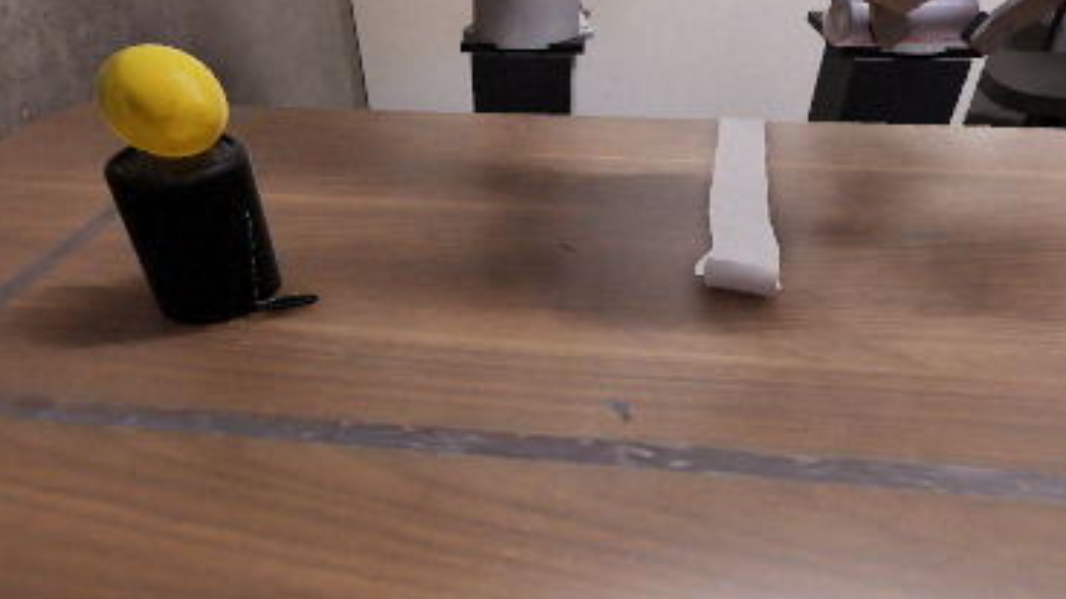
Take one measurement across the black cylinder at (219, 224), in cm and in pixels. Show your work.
True size ~ 7.8 cm
Endpoints: (139, 258), (263, 206)
Apparent size = sqrt((263 - 139)**2 + (258 - 206)**2) = 134 px
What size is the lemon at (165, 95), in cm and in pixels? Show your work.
True size ~ 5.9 cm
Endpoints: (123, 138), (199, 62)
Apparent size = sqrt((199 - 123)**2 + (138 - 62)**2) = 107 px
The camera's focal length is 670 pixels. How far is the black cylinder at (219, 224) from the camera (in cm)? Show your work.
Distance from the camera = focal length * true size / apparent size = 670 * 7.8 / 134 = 39.0 cm
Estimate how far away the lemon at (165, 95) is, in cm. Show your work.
Distance from the camera = focal length * true size / apparent size = 670 * 5.9 / 107 = 36.9 cm
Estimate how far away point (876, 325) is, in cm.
40.7
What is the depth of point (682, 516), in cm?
30.0
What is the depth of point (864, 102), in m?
0.884
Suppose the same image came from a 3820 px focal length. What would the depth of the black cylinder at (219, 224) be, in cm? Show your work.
Distance from the camera = focal length * true size / apparent size = 3820 * 7.8 / 134 = 222.4 cm
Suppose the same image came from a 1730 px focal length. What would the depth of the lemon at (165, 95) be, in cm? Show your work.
Distance from the camera = focal length * true size / apparent size = 1730 * 5.9 / 107 = 95.4 cm
